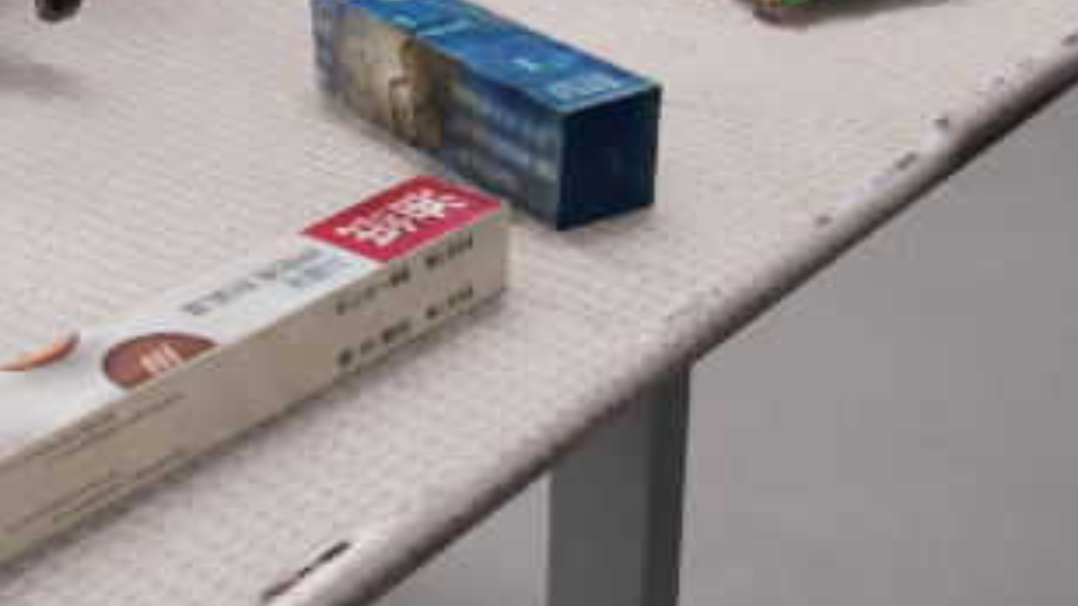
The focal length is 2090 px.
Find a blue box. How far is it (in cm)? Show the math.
Location: (449, 64)
Endpoints: (448, 171), (513, 21)
Size in pixels = √((513 − 448)² + (171 − 21)²) = 163 px
True size ≈ 7.1 cm
Distance from the camera = focal length × true size / size in pixels = 2090 × 7.1 / 163 = 91.0 cm
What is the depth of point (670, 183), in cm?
86.0
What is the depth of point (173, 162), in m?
0.899
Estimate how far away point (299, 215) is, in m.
0.844
